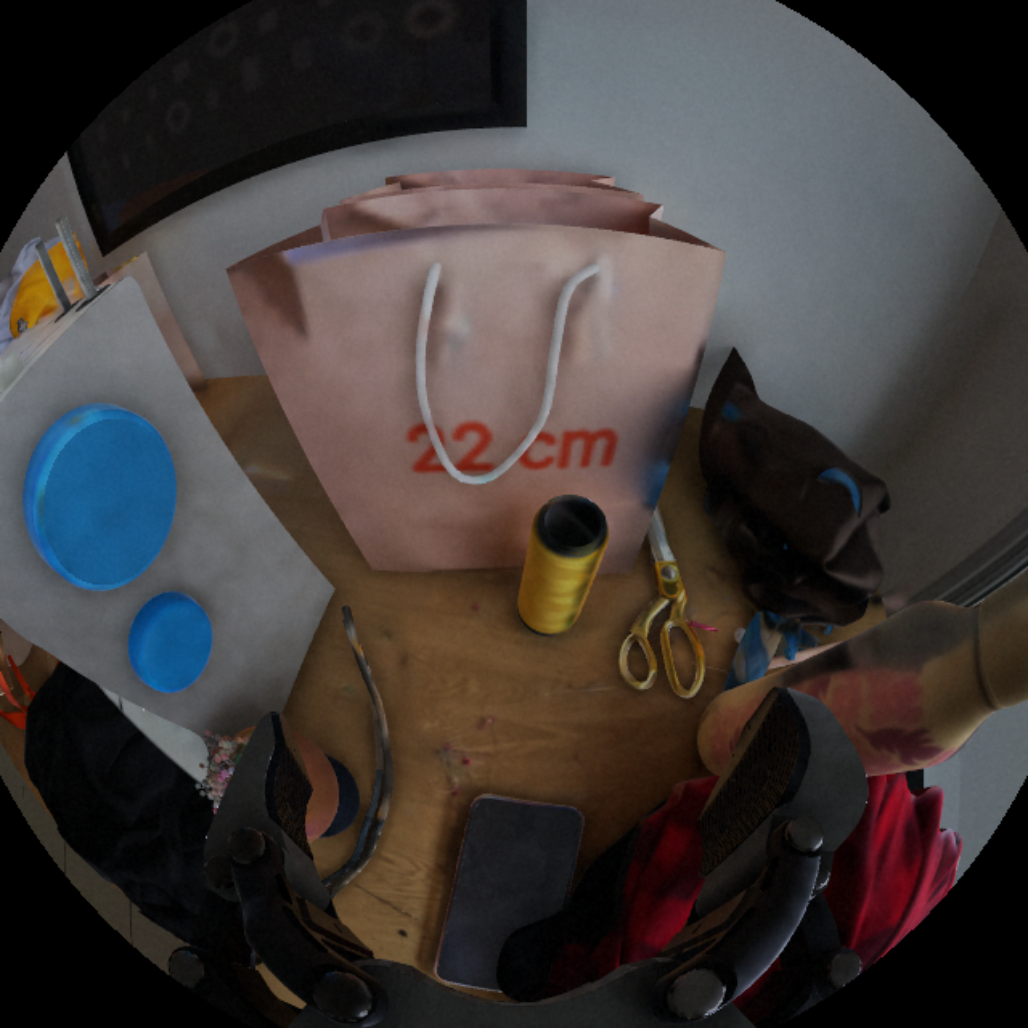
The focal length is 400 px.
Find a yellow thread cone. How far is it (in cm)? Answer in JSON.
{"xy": [546, 596], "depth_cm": 23.9}
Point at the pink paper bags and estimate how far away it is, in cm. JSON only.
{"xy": [466, 403], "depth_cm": 20.0}
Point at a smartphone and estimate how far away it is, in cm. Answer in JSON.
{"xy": [487, 898], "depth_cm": 17.7}
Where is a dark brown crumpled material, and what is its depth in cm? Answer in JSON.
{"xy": [742, 440], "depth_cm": 33.2}
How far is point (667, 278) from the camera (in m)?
0.152
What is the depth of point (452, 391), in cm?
19.3
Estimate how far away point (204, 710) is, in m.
0.163
